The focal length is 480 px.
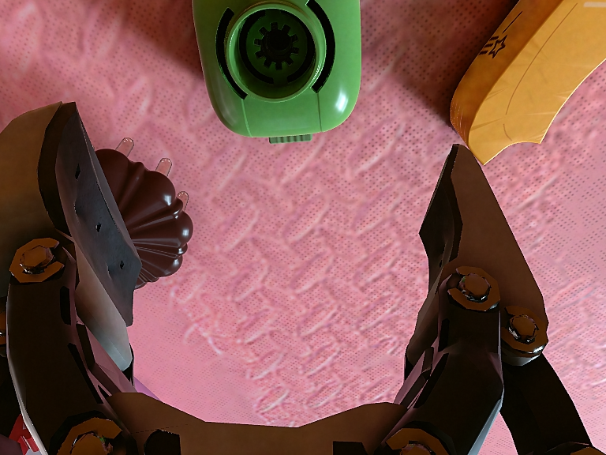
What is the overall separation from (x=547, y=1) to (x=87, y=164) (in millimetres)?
141

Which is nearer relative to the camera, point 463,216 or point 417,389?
point 417,389

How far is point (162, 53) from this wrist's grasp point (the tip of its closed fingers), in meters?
0.075

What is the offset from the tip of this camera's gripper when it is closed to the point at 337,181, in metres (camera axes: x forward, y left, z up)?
(0.080, -0.022, -0.005)

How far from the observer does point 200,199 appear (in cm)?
21.1

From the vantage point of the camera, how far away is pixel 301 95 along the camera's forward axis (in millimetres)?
149

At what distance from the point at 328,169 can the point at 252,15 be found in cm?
7.3

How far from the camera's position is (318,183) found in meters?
0.208

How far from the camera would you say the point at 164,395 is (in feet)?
0.951

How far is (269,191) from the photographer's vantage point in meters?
0.210

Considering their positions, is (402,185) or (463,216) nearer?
(463,216)

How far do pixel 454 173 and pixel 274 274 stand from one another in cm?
14.1

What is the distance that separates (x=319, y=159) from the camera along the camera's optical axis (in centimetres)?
20.1

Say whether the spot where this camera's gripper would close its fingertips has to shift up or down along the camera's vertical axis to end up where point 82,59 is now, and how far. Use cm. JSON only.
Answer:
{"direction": "up", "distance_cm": 3.8}

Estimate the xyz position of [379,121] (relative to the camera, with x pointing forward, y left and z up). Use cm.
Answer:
(19.2, -3.0, 4.2)

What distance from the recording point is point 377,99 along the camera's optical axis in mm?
187

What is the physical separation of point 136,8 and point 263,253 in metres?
0.118

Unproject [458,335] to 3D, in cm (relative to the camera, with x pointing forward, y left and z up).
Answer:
(7.8, -2.5, -1.7)

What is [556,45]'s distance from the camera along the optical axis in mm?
154

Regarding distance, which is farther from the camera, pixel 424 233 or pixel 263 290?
pixel 263 290

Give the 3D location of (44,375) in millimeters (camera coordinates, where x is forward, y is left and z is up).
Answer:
(64, 36, -20)

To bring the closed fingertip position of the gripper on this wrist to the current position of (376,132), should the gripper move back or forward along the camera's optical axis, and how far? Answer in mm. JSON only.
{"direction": "forward", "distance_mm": 67}

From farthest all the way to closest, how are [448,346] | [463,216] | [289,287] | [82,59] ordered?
[289,287] > [82,59] > [463,216] > [448,346]

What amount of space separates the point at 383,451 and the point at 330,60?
0.128 metres

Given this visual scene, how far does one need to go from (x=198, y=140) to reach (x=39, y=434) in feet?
0.486

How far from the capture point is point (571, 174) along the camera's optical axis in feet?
0.682

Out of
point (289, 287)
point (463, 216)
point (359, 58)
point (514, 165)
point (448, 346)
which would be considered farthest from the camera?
point (289, 287)
